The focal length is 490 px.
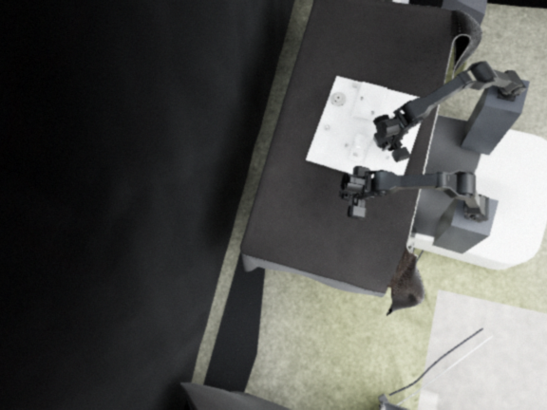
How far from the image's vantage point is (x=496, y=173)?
7.614 feet

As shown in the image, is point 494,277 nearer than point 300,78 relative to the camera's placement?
No

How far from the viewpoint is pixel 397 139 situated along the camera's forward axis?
1753 millimetres

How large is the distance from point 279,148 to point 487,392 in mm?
1584

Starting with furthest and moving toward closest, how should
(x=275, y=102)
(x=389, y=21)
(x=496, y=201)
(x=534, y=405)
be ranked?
1. (x=275, y=102)
2. (x=534, y=405)
3. (x=389, y=21)
4. (x=496, y=201)

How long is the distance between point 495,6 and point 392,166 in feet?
5.29

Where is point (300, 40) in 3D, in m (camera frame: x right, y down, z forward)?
(0.168, -1.012, 3.000)

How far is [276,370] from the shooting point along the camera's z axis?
257.5cm

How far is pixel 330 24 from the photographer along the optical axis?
209.6 cm

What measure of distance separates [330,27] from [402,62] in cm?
34.9

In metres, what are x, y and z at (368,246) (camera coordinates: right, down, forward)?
(0.363, 0.157, 1.851)

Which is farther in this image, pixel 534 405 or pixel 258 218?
pixel 534 405

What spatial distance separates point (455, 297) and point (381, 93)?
3.887ft

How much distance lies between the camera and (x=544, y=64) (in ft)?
8.88

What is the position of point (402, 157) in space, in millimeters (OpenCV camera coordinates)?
(464, -173, 1756)

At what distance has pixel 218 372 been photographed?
2612 mm

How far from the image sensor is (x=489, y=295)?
2.48m

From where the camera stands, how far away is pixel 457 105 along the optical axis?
2.74 meters

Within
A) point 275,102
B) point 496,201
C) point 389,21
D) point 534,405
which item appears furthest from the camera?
point 275,102

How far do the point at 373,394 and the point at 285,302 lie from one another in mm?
644

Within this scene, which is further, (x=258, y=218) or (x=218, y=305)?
(x=218, y=305)

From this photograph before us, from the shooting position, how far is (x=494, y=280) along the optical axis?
8.179 feet

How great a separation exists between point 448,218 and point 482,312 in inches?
31.34
